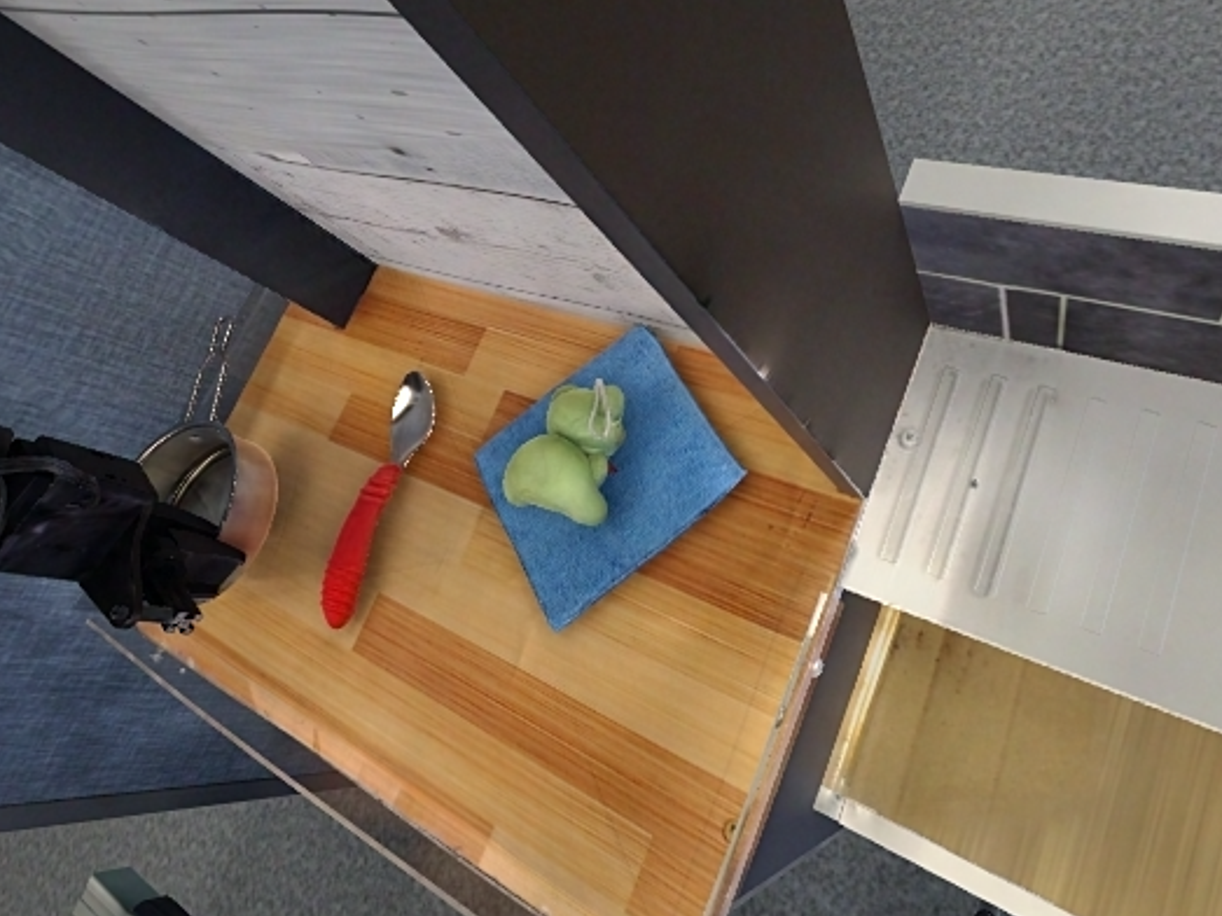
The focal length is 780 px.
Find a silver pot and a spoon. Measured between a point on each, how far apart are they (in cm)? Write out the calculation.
Silver pot: at (204, 484), depth ≈ 43.1 cm
Spoon: at (339, 576), depth ≈ 39.2 cm
Difference across the image ≈ 10.3 cm
Depth difference = 43.1 - 39.2 = 3.9 cm
Total distance = √(difference across the image² + depth difference²) = √(10.3² + 3.9²) = 11.0 cm
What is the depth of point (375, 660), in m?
0.389
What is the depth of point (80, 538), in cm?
30.7
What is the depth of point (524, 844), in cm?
33.0
